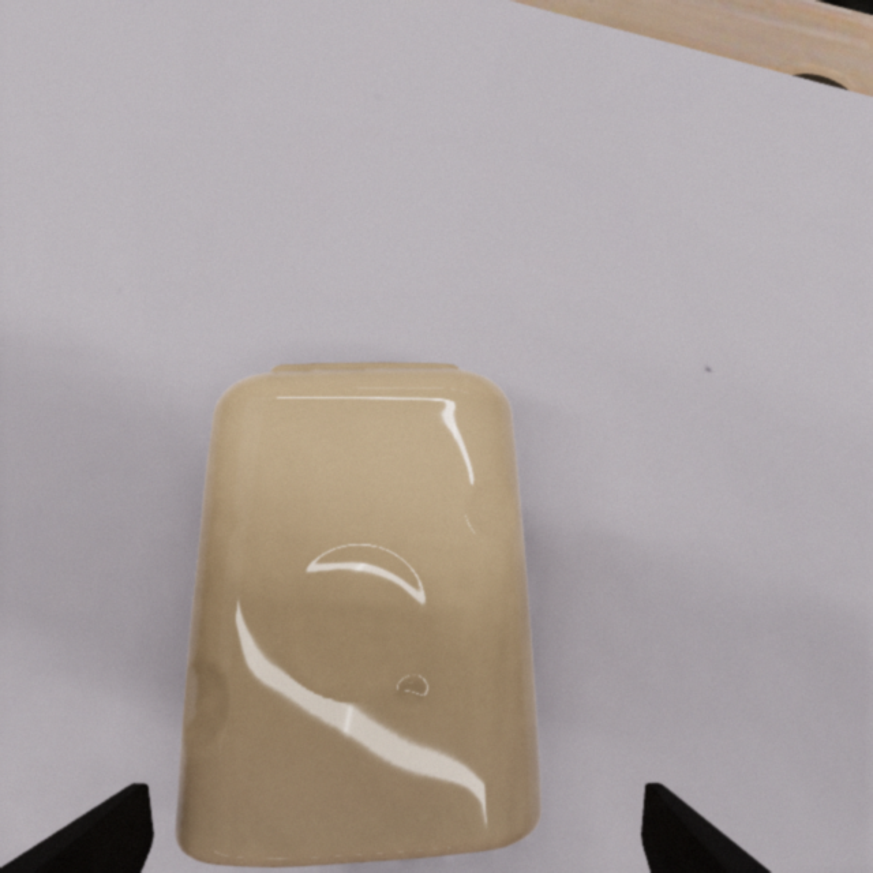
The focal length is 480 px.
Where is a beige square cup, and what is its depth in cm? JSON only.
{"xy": [411, 595], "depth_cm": 10.7}
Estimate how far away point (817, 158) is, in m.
0.243
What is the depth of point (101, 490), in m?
0.196
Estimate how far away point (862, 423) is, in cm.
20.8
